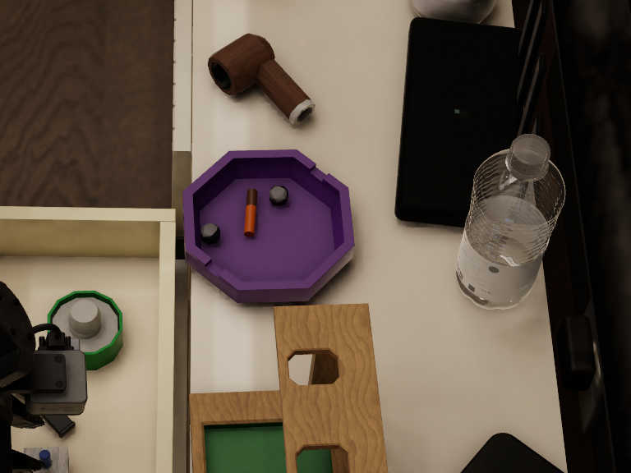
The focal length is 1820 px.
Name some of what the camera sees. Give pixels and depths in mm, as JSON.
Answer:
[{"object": "green round container", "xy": [91, 363], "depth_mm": 1560}, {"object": "black flat box", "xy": [453, 94], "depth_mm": 1585}, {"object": "smoking pipe", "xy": [247, 69], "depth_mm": 1574}, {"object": "ashtray", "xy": [310, 243], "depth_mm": 1513}, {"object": "clear bottle", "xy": [518, 217], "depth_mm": 1376}]

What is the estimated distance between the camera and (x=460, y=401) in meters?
1.448

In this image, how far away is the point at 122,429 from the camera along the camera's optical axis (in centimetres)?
154.3

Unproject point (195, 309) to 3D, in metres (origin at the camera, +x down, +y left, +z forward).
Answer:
(0.059, 0.097, 1.477)

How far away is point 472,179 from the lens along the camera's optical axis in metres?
1.536

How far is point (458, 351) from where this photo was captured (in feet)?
4.834

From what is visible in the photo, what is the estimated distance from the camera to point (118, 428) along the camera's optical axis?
1543 mm

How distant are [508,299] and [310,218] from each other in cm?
18.1

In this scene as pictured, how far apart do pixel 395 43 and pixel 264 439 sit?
422 mm

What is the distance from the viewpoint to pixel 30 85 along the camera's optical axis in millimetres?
2130

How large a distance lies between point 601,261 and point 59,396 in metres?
0.470

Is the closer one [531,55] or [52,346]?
[52,346]

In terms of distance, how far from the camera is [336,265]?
4.867ft

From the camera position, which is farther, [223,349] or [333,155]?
[333,155]

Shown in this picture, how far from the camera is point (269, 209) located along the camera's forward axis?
5.014 feet

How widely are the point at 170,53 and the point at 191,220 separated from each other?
71.5 cm

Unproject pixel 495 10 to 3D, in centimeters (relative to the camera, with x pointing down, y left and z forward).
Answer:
(-20.8, -16.6, 167.7)

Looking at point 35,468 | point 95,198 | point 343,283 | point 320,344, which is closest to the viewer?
point 320,344
